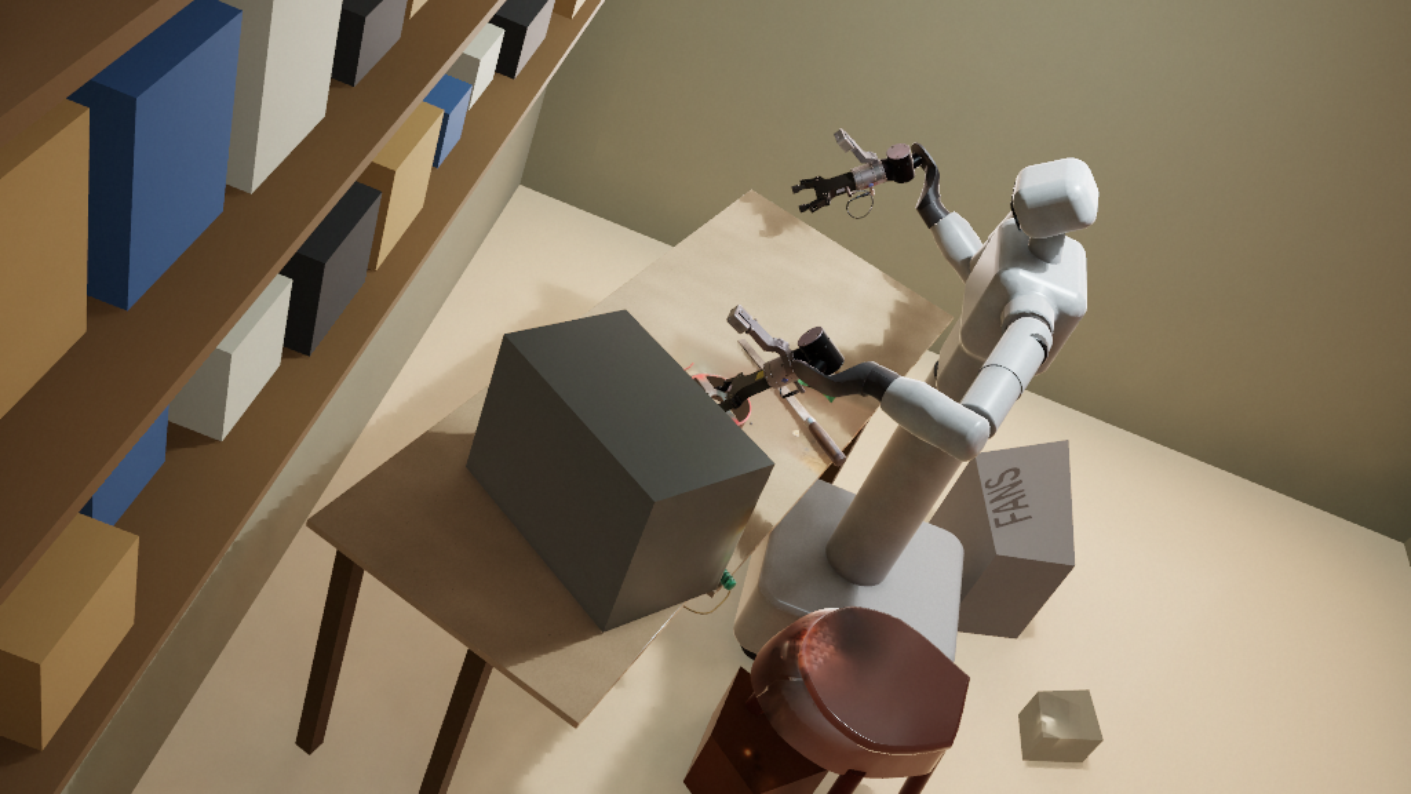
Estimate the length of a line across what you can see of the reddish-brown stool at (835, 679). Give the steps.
Real size: about 42.9 cm
Opposite edges: (781, 630), (935, 768)
Size in pixels = sqrt((935 - 781)^2 + (768 - 630)^2) = 207 px
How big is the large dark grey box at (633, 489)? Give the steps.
Real size: about 57.3 cm
Opposite edges: (499, 348), (720, 581)
Size in pixels = sqrt((720 - 499)^2 + (581 - 348)^2) = 321 px
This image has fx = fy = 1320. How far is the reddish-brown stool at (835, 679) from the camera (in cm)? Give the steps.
Depth = focal length * real size / size in pixels = 1320 * 42.9 / 207 = 273.6 cm
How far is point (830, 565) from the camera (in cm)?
327.7
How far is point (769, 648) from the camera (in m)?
2.848
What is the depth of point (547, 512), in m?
2.277
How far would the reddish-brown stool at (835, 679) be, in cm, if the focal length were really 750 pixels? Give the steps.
Depth = focal length * real size / size in pixels = 750 * 42.9 / 207 = 155.4 cm
